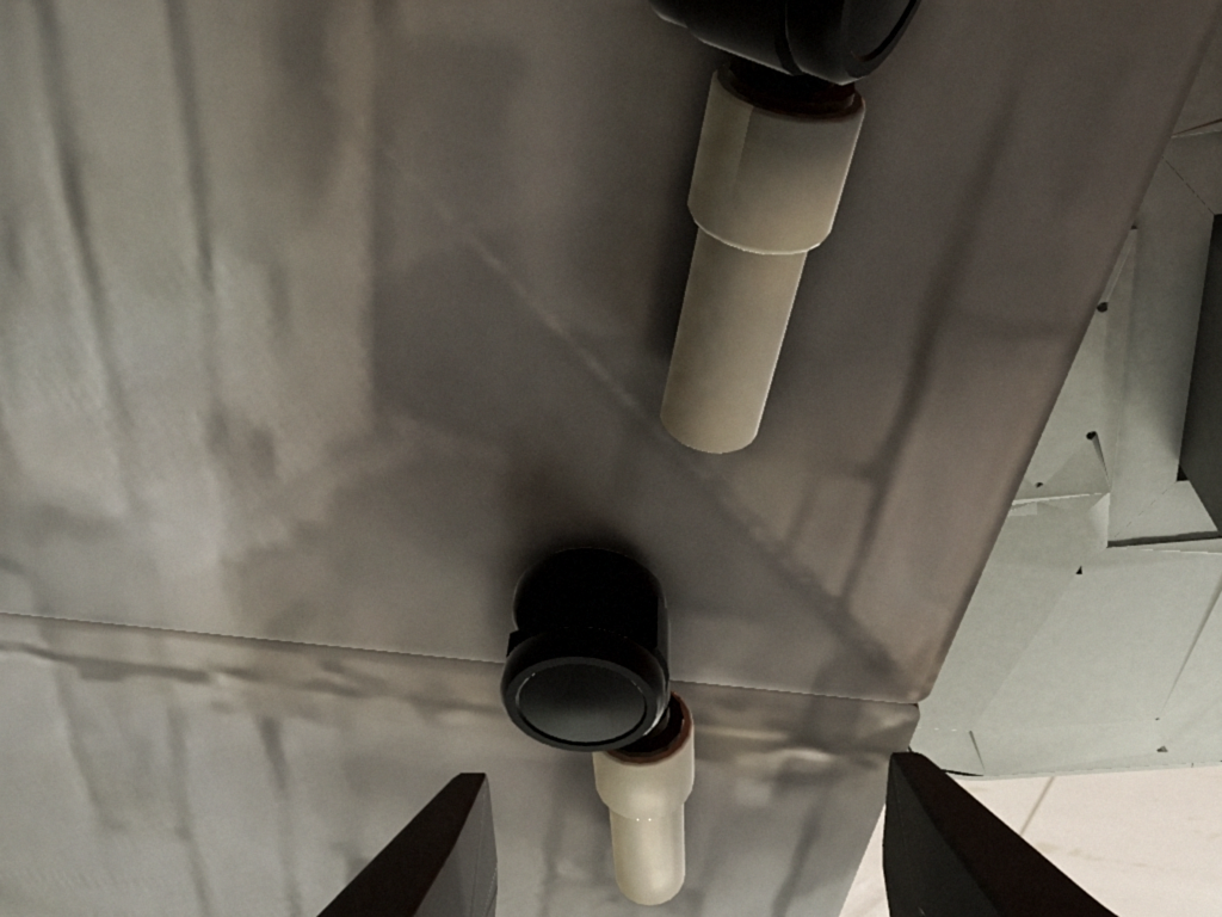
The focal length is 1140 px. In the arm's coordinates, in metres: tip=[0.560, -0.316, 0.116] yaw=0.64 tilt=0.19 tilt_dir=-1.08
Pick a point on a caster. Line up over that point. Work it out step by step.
Caster: at (802, 109)
Where the gripper would land: (687, 401)
Error right in the picture: about 0.015 m
Error up in the picture: about 0.046 m
Picture right, in the arm's axes = (cos(yaw), sin(yaw)) = (cos(0.64), sin(0.64)) = (0.802, 0.597)
Picture up, in the arm's axes = (-sin(yaw), cos(yaw)) = (-0.597, 0.802)
Move = error right * picture right + error up * picture up = 0.015 * (0.802, 0.597) + 0.046 * (-0.597, 0.802) = (-0.015, 0.046) m
Goal = tip + move = (0.560, -0.316) + (-0.015, 0.046) = (0.545, -0.270) m
Distance to move = sqrt((-0.015)^2 + 0.046^2) = 0.048 m
Already lined up (within 0.02 m)? 0.048 >= 0.02, so no
